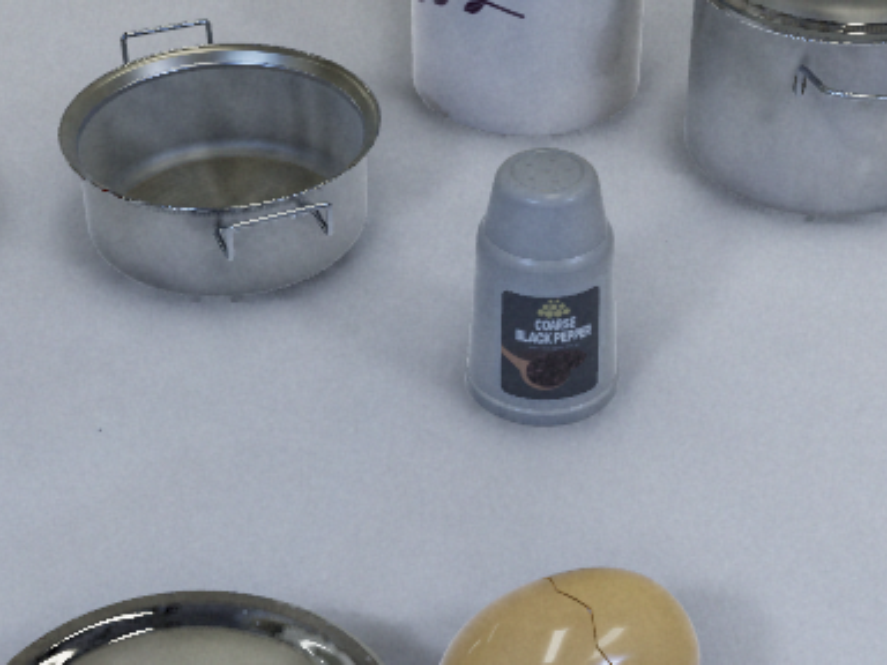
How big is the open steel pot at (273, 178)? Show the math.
Physical size ≈ 10.1 cm
Opposite edges: (62, 115), (367, 214)
Size in the image = √((367 - 62)² + (214 - 115)²) = 321 px
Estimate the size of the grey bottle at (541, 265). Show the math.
Physical size ≈ 7.8 cm
Opposite edges: (541, 147), (541, 427)
Size in the image = 427 - 147 = 280 px
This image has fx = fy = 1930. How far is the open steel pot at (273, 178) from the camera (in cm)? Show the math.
Distance from the camera = focal length · physical size / size in the image = 1930 · 10.1 / 321 = 60.7 cm
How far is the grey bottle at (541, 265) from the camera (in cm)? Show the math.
Distance from the camera = focal length · physical size / size in the image = 1930 · 7.8 / 280 = 53.8 cm
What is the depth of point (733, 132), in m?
0.619
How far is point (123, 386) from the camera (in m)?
0.558
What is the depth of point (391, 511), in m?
0.515
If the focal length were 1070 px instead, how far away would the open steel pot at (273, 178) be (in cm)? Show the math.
Distance from the camera = focal length · physical size / size in the image = 1070 · 10.1 / 321 = 33.7 cm
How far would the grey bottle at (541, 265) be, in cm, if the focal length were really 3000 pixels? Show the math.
Distance from the camera = focal length · physical size / size in the image = 3000 · 7.8 / 280 = 83.6 cm
